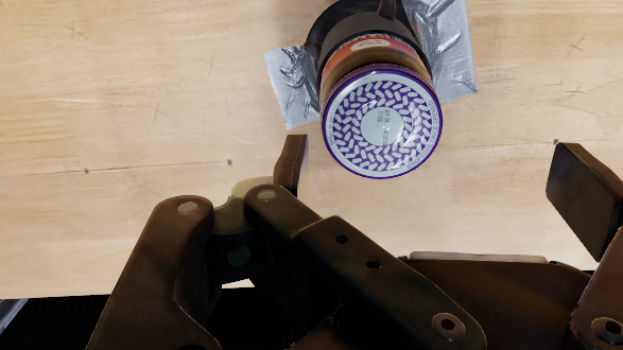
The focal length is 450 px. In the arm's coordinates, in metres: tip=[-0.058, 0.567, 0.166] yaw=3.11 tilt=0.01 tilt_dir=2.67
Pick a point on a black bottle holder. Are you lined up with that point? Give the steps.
Black bottle holder: pixel (358, 15)
Where the gripper would land: (400, 87)
Offset right in the image ~ -0.019 m
Offset up in the image ~ 0.016 m
Image right, in the arm's axes = (cos(yaw), sin(yaw)) = (cos(3.11), sin(3.11)) = (-1.000, 0.032)
Image up, in the arm's axes = (-sin(yaw), cos(yaw)) = (-0.032, -1.000)
Move = offset right * image right + offset up * image up = -0.019 * (-1.000, 0.032) + 0.016 * (-0.032, -1.000) = (0.018, -0.017) m
Target = tip + move = (-0.058, 0.567) + (0.018, -0.017) = (-0.040, 0.550) m
Length of the move = sqrt(0.018**2 + (-0.017)**2) = 0.025 m
Lined up (within 0.02 m)? 0.025 >= 0.02, so no
